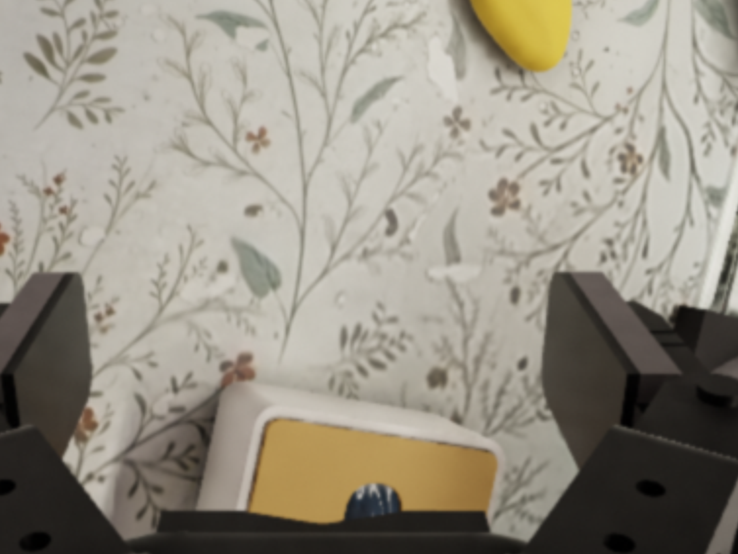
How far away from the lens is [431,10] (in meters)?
0.473

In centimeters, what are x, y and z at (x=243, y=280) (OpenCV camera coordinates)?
(-5.9, 0.2, 44.7)

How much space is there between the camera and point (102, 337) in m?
0.424

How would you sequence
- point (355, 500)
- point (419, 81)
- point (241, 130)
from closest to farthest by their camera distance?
point (355, 500) → point (241, 130) → point (419, 81)

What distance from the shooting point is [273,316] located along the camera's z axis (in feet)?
1.489

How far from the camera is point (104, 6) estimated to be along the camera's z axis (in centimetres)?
41.3

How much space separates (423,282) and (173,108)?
15.0 cm

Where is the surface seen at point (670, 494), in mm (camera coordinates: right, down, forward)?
(26, 19, 84)

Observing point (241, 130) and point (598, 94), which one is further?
point (598, 94)

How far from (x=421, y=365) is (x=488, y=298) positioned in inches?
1.94

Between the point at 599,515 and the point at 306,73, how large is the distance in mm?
391

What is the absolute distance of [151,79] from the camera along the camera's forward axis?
1.390ft

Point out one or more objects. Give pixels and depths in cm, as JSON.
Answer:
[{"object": "rectangular box", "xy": [220, 486], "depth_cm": 41.7}]

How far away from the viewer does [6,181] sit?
15.86 inches

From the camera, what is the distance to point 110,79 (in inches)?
16.40

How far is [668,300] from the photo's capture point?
54.1 centimetres

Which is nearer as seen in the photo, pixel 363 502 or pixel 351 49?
pixel 363 502

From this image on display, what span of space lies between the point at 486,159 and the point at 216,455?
0.199 meters
